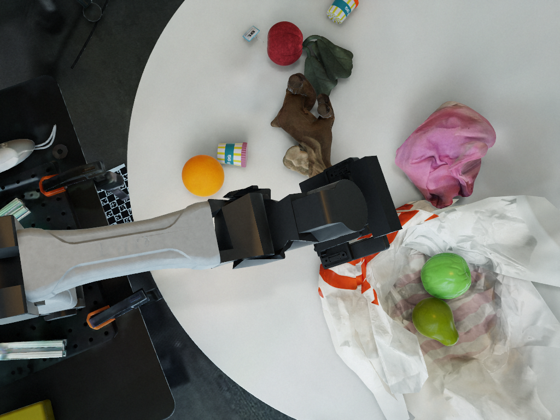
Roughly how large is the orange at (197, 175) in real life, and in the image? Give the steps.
True size ≈ 7.2 cm
Opposite edges: (181, 175), (224, 175)
Size in pixels = 224 - 181 = 43 px
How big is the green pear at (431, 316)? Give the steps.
True size ≈ 7.6 cm
Opposite edges: (413, 308), (456, 328)
Size in pixels = sqrt((456 - 413)^2 + (328 - 308)^2) = 47 px
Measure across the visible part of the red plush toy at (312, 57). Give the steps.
True size ≈ 14.7 cm
Opposite edges: (273, 25), (338, 78)
Size in pixels = sqrt((338 - 273)^2 + (78 - 25)^2) = 84 px
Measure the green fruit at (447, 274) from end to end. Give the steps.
True size ≈ 8.0 cm
Opposite edges: (423, 284), (468, 267)
Size in pixels = sqrt((468 - 423)^2 + (284 - 267)^2) = 48 px
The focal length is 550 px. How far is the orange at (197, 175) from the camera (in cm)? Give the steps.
Distance = focal length * true size / size in pixels = 550 * 7.2 / 43 = 92.1 cm
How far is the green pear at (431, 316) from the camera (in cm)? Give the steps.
Distance = focal length * true size / size in pixels = 550 * 7.6 / 47 = 88.9 cm
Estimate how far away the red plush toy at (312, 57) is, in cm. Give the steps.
Distance = focal length * true size / size in pixels = 550 * 14.7 / 84 = 96.2 cm
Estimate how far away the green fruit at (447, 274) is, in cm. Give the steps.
Distance = focal length * true size / size in pixels = 550 * 8.0 / 48 = 91.7 cm
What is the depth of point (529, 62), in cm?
106.3
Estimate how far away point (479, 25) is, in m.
1.067
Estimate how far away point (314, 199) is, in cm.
55.6
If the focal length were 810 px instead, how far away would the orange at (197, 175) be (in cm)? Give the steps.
Distance = focal length * true size / size in pixels = 810 * 7.2 / 43 = 135.6 cm
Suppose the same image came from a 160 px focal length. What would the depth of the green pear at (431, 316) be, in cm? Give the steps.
Distance = focal length * true size / size in pixels = 160 * 7.6 / 47 = 25.9 cm
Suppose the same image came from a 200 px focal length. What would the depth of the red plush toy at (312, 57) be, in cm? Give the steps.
Distance = focal length * true size / size in pixels = 200 * 14.7 / 84 = 35.0 cm
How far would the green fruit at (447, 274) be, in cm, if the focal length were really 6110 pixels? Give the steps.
Distance = focal length * true size / size in pixels = 6110 * 8.0 / 48 = 1018.3 cm
